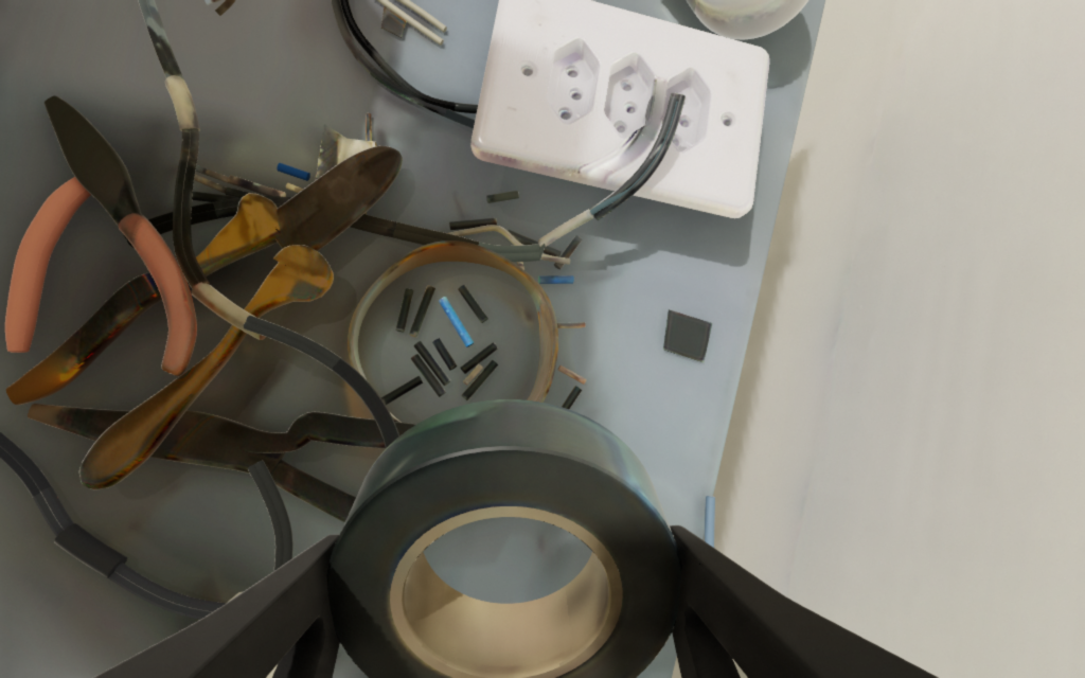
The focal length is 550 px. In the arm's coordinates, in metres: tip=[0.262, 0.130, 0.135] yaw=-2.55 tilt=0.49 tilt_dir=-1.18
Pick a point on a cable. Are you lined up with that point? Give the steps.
Cable: at (182, 194)
Going straight down, the gripper lands at: (483, 485)
Offset right in the picture: about -0.114 m
Offset up in the picture: about 0.112 m
Picture right, in the arm's axes = (cos(yaw), sin(yaw)) = (cos(-2.55), sin(-2.55)) = (-0.830, -0.558)
Picture up, in the arm's axes = (-sin(yaw), cos(yaw)) = (0.558, -0.830)
Move = offset right * picture right + offset up * picture up = -0.114 * (-0.830, -0.558) + 0.112 * (0.558, -0.830) = (0.157, -0.029) m
Target = tip + move = (0.262, 0.130) + (0.157, -0.029) = (0.419, 0.101) m
Length of the move = sqrt(0.157^2 + (-0.029)^2) = 0.160 m
Lined up (within 0.02 m)? 0.160 >= 0.02, so no
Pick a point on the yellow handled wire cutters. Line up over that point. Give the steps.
Yellow handled wire cutters: at (317, 218)
Going straight down, the gripper lands at: (483, 485)
Offset right in the picture: about -0.064 m
Offset up in the picture: about 0.103 m
Picture right, in the arm's axes = (cos(yaw), sin(yaw)) = (cos(-2.55), sin(-2.55)) = (-0.830, -0.558)
Picture up, in the arm's axes = (-sin(yaw), cos(yaw)) = (0.558, -0.830)
Move = offset right * picture right + offset up * picture up = -0.064 * (-0.830, -0.558) + 0.103 * (0.558, -0.830) = (0.111, -0.050) m
Target = tip + move = (0.262, 0.130) + (0.111, -0.050) = (0.373, 0.080) m
Length of the move = sqrt(0.111^2 + (-0.050)^2) = 0.122 m
Lined up before moving (within 0.02 m)? 0.122 >= 0.02, so no
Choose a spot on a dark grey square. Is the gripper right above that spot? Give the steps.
Dark grey square: at (687, 340)
Going straight down, the gripper lands at: (483, 485)
Offset right in the picture: about 0.093 m
Offset up in the picture: about 0.058 m
Picture right, in the arm's axes = (cos(yaw), sin(yaw)) = (cos(-2.55), sin(-2.55)) = (-0.830, -0.558)
Picture up, in the arm's axes = (-sin(yaw), cos(yaw)) = (0.558, -0.830)
Move = offset right * picture right + offset up * picture up = 0.093 * (-0.830, -0.558) + 0.058 * (0.558, -0.830) = (-0.045, -0.100) m
Target = tip + move = (0.262, 0.130) + (-0.045, -0.100) = (0.217, 0.030) m
Length of the move = sqrt((-0.045)^2 + (-0.100)^2) = 0.110 m
Lined up (within 0.02 m)? 0.110 >= 0.02, so no
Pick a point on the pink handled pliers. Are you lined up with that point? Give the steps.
Pink handled pliers: at (108, 185)
Going straight down, the gripper lands at: (483, 485)
Offset right in the picture: about -0.142 m
Offset up in the picture: about 0.116 m
Picture right, in the arm's axes = (cos(yaw), sin(yaw)) = (cos(-2.55), sin(-2.55)) = (-0.830, -0.558)
Picture up, in the arm's axes = (-sin(yaw), cos(yaw)) = (0.558, -0.830)
Move = offset right * picture right + offset up * picture up = -0.142 * (-0.830, -0.558) + 0.116 * (0.558, -0.830) = (0.183, -0.017) m
Target = tip + move = (0.262, 0.130) + (0.183, -0.017) = (0.445, 0.113) m
Length of the move = sqrt(0.183^2 + (-0.017)^2) = 0.184 m
Lined up (within 0.02 m)? 0.184 >= 0.02, so no
